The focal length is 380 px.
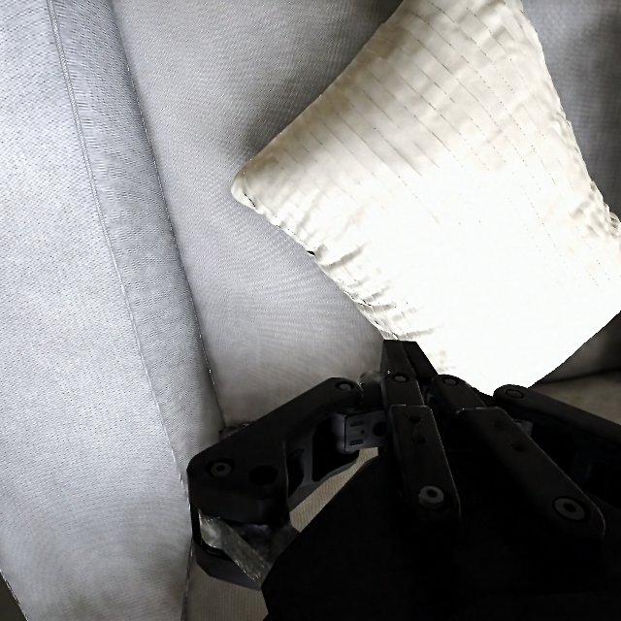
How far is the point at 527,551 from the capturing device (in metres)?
0.07

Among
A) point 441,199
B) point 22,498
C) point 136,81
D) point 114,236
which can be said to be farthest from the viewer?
point 22,498

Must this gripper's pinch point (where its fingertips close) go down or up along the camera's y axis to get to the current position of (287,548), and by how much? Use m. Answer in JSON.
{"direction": "down", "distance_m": 0.021}

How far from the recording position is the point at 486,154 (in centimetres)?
28.8

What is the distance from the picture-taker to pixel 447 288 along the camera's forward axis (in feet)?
1.09

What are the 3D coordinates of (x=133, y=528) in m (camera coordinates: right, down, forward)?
(-0.207, 0.255, 0.444)

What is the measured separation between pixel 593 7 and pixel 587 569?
0.53m

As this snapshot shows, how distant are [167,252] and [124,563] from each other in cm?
37.7

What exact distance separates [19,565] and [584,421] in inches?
23.88

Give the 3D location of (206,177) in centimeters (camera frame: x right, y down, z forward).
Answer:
(-11.2, -14.4, 41.0)

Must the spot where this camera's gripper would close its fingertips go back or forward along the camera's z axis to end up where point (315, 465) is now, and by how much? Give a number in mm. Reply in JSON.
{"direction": "back", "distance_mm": 51}

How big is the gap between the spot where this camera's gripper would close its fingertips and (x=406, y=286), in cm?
18.0

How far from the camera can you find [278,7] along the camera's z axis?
1.153 feet

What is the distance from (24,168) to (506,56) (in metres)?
0.39

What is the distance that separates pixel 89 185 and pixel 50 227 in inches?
1.97

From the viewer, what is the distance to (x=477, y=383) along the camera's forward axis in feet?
1.33

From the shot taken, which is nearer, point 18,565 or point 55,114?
point 55,114

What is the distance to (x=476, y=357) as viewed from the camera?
37.8 centimetres

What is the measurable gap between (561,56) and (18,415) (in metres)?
0.67

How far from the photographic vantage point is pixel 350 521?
74mm

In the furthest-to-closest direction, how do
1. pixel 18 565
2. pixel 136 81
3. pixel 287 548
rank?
pixel 18 565 → pixel 136 81 → pixel 287 548

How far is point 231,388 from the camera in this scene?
53.8 cm

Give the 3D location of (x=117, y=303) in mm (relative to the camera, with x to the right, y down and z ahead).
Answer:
(-186, -7, 367)

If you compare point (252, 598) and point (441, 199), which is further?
point (252, 598)

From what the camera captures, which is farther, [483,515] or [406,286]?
[406,286]

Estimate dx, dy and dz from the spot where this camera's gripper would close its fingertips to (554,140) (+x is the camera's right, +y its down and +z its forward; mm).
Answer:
(156, -158, 135)

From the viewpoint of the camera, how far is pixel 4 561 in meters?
0.45
